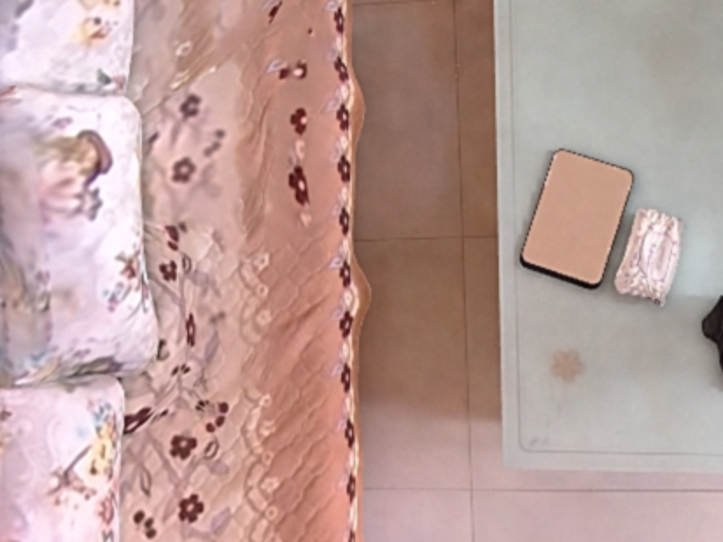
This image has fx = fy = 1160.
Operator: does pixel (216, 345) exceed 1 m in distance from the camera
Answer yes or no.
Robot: yes
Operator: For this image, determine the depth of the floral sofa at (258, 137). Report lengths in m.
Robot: ~2.53 m
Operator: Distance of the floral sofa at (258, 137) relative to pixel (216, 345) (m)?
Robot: ~0.46 m
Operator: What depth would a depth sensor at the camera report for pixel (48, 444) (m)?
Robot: ~2.34 m
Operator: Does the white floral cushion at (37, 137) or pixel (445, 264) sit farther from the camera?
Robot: pixel (445, 264)
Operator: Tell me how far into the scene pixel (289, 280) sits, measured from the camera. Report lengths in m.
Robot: ~2.50 m
